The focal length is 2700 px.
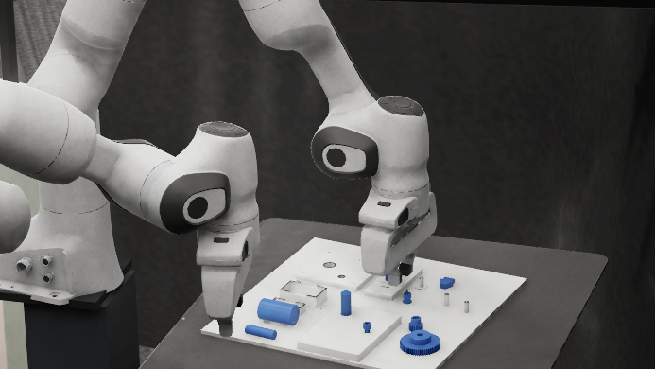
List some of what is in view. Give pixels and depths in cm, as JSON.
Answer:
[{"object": "thin blue rod", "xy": [264, 334], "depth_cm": 414.0}, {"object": "large blue cylinder", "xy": [271, 312], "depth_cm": 418.1}, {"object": "blue round gear", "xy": [414, 340], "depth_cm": 409.1}]

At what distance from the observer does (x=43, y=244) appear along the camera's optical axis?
14.039 ft

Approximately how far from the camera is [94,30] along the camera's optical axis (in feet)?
13.52

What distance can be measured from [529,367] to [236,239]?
1.890 ft

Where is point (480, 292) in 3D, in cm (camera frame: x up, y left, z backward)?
(-17.2, -24.3, -428.3)

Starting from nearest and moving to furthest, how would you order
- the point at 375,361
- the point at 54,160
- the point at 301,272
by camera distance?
the point at 54,160 < the point at 375,361 < the point at 301,272

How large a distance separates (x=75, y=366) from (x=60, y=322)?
8.0cm

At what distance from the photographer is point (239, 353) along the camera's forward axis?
4116 millimetres

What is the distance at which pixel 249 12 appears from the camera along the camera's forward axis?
407.2 centimetres

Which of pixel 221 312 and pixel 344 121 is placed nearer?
pixel 221 312

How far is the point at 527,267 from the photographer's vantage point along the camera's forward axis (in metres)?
4.38

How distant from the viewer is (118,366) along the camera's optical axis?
436.7 cm

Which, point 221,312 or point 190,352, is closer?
point 221,312

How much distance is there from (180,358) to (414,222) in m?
0.42

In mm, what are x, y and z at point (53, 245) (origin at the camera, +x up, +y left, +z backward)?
(-96, 434, -4271)

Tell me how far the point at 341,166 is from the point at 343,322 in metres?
0.24

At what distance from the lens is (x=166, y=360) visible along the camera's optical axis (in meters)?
4.10

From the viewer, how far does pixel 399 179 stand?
4.12 m
